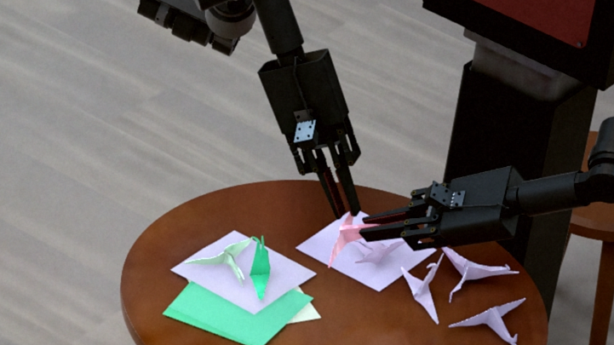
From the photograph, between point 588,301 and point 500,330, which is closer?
point 500,330

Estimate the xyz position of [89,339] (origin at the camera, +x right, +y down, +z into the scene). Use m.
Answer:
(-0.362, 0.279, 4.881)

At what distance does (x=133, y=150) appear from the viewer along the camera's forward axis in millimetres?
5385

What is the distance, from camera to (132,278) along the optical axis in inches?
158.12

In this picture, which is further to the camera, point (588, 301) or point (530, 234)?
point (588, 301)

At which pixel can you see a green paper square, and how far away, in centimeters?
(186, 304), 397.5 centimeters

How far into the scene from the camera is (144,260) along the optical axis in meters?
4.057

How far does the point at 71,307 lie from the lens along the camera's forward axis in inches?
194.95

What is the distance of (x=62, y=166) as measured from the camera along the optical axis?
17.420ft

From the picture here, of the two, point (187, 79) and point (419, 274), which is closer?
point (419, 274)

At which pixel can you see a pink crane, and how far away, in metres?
(350, 234), 3.951 metres

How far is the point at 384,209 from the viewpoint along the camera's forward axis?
13.917ft

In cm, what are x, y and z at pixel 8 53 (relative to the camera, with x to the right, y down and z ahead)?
(-57.3, -22.9, 561.7)

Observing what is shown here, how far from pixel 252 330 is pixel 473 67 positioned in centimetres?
57.8

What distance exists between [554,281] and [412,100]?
4.024ft

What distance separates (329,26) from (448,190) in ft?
6.680

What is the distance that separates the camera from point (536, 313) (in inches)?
160.25

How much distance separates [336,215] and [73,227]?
126.8 cm

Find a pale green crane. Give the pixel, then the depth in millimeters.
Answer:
(229, 250), 4062 millimeters

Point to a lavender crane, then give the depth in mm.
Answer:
[490, 314], 4019 mm

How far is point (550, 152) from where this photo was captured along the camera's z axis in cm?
425.9
